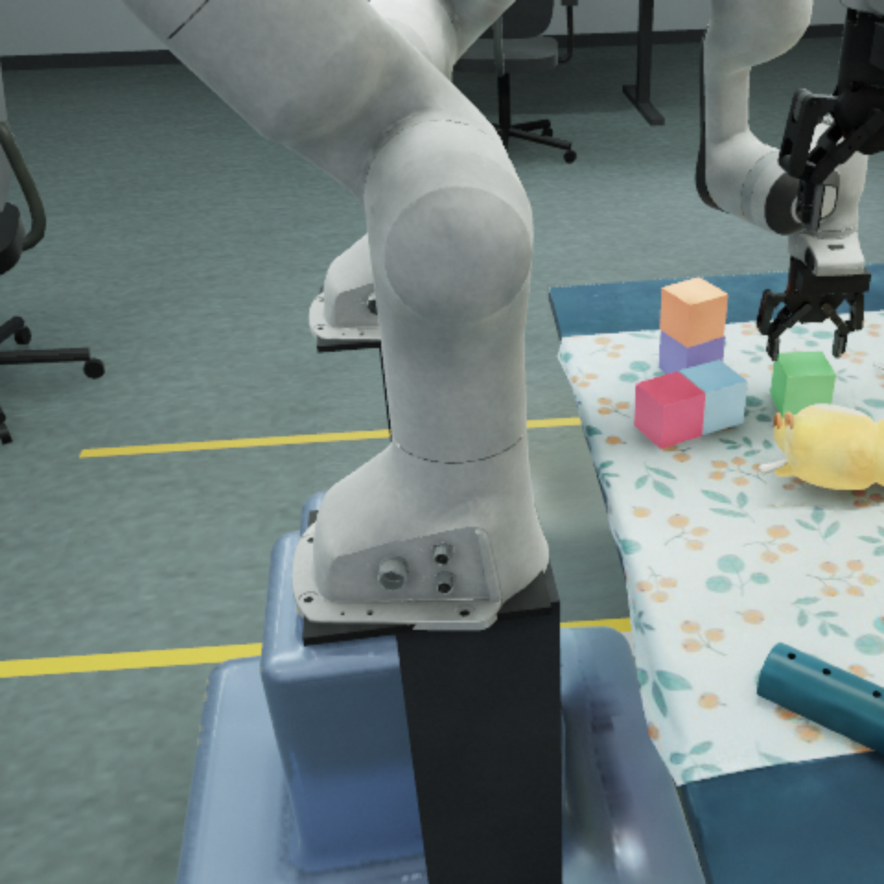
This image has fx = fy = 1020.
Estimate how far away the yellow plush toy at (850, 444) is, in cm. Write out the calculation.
Real size: about 10.4 cm
Edges: (846, 489), (854, 408)
Apparent size = sqrt((854 - 846)^2 + (489 - 408)^2) = 81 px
Depth = focal length * real size / apparent size = 1020 * 10.4 / 81 = 131.0 cm
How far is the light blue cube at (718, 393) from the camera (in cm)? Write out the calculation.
Real size: about 9.7 cm
Edges: (709, 362), (728, 426)
Apparent size = sqrt((728 - 709)^2 + (426 - 362)^2) = 67 px
Depth = focal length * real size / apparent size = 1020 * 9.7 / 67 = 147.7 cm
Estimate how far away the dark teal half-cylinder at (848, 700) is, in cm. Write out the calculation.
Real size: about 5.9 cm
Edges: (835, 732), (859, 677)
Apparent size = sqrt((859 - 835)^2 + (732 - 677)^2) = 60 px
Depth = focal length * real size / apparent size = 1020 * 5.9 / 60 = 100.3 cm
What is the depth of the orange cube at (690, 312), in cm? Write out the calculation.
Real size: about 9.5 cm
Edges: (661, 311), (725, 314)
Apparent size = sqrt((725 - 661)^2 + (314 - 311)^2) = 64 px
Depth = focal length * real size / apparent size = 1020 * 9.5 / 64 = 151.4 cm
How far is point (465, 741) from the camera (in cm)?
94.6
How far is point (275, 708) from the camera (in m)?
1.17
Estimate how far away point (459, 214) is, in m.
0.62
